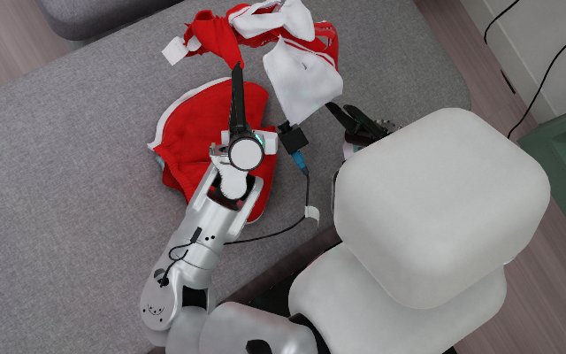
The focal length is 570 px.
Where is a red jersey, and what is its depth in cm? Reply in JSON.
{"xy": [212, 33], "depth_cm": 72.2}
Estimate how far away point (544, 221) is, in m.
1.722
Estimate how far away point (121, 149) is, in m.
1.032
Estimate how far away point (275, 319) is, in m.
0.657
